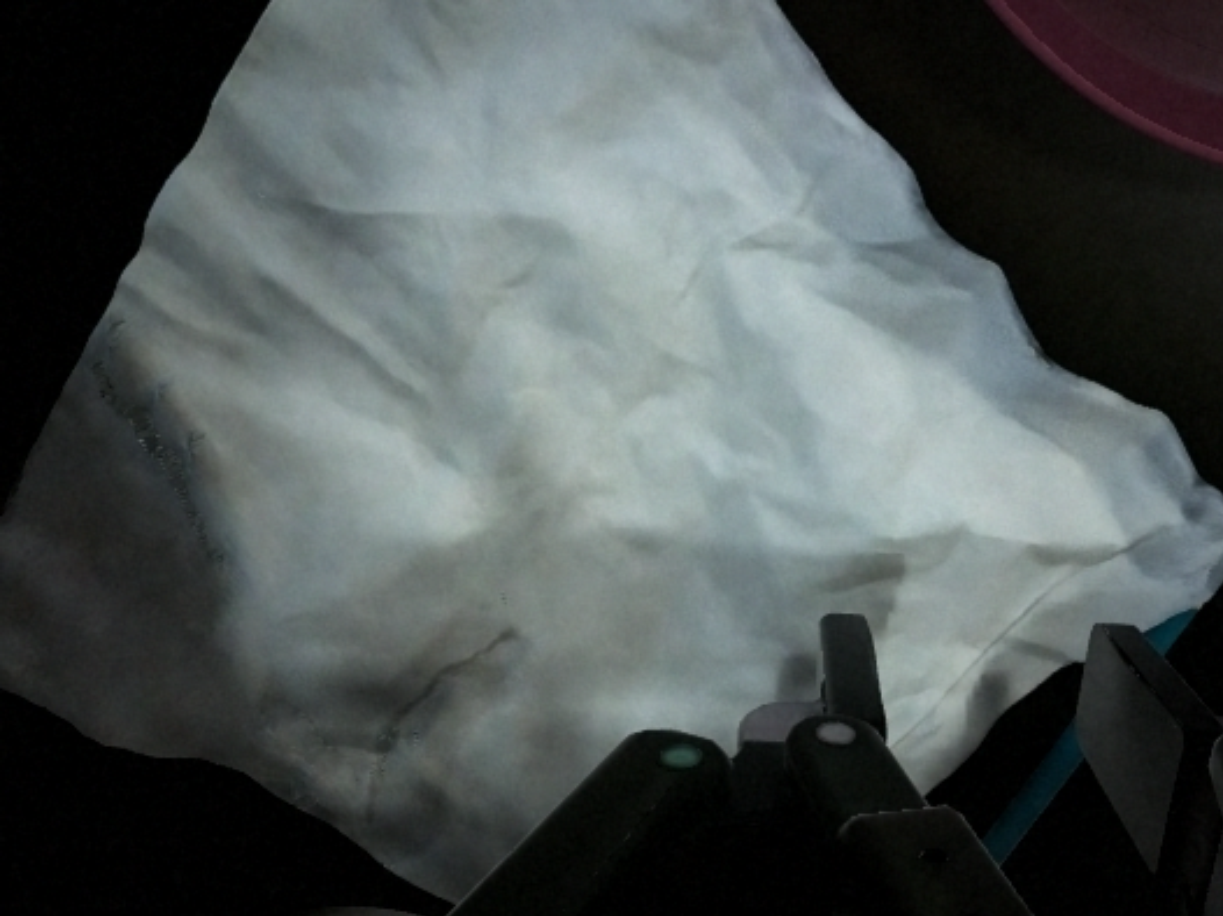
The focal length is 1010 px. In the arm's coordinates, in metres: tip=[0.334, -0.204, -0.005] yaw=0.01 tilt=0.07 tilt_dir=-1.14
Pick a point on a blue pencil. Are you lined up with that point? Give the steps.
Blue pencil: at (1070, 754)
Going straight down, the gripper lands at: (924, 570)
Error right in the picture: about 0.041 m
Error up in the picture: about -0.048 m
Picture right, in the arm's axes = (cos(yaw), sin(yaw)) = (cos(0.01), sin(0.01)) = (1.000, 0.010)
Picture up, in the arm's axes = (-sin(yaw), cos(yaw)) = (-0.010, 1.000)
Move = error right * picture right + error up * picture up = 0.041 * (1.000, 0.010) + (-0.048) * (-0.010, 1.000) = (0.041, -0.048) m
New position = tip + move = (0.334, -0.204) + (0.041, -0.048) = (0.375, -0.252) m
Length of the move = sqrt(0.041^2 + (-0.048)^2) = 0.063 m
Lined up (within 0.02 m)? 0.063 >= 0.02, so no
